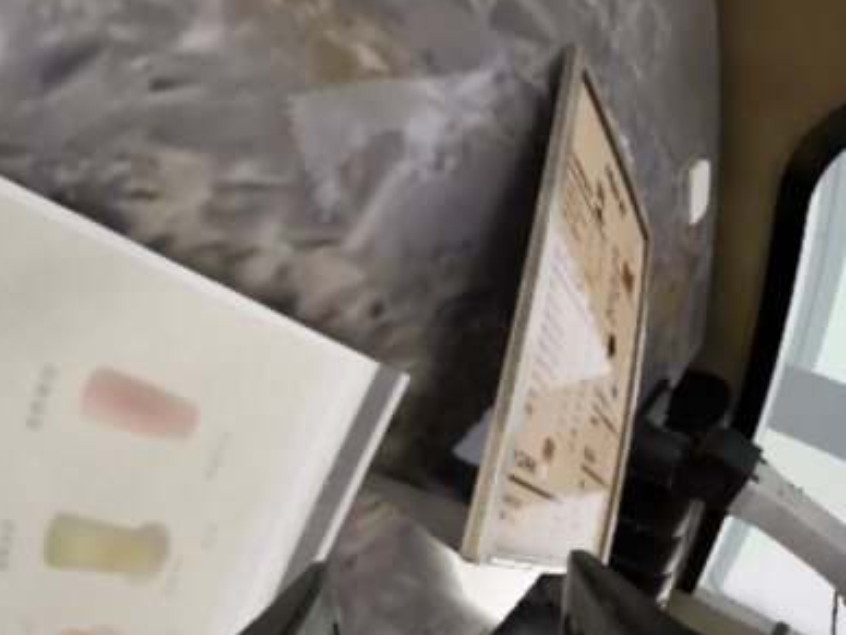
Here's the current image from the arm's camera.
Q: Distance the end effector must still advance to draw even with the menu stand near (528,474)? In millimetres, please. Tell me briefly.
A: About 129 mm along the axis.
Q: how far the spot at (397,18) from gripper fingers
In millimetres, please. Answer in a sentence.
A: I'd put it at 217 mm.
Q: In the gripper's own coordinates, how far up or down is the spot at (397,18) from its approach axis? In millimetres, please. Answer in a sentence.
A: The TCP, moving up or down in gripper coordinates to center on the spot at (397,18), needs to go 143 mm up.
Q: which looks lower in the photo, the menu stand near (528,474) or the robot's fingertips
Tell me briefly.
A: The robot's fingertips are lower in the photo.
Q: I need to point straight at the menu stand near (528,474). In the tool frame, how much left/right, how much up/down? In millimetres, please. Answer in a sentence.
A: Move the gripper 43 mm to the right and 60 mm down.
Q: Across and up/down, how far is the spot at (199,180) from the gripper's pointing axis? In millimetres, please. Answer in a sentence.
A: Aligning the claw with the spot at (199,180) in the tool frame takes 81 mm to the left and 75 mm up.
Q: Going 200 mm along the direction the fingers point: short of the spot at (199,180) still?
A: Nope
